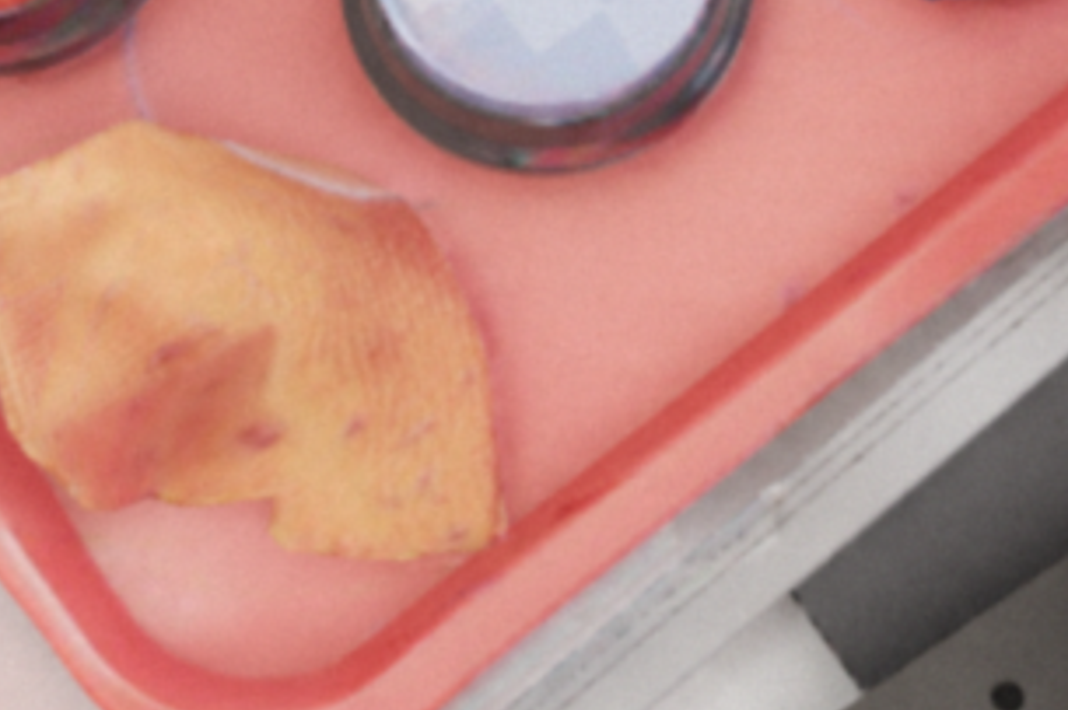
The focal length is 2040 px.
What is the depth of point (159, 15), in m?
0.45
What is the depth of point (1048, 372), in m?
0.41
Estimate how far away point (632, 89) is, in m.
0.41
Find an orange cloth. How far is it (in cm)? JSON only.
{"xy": [110, 288], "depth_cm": 42.3}
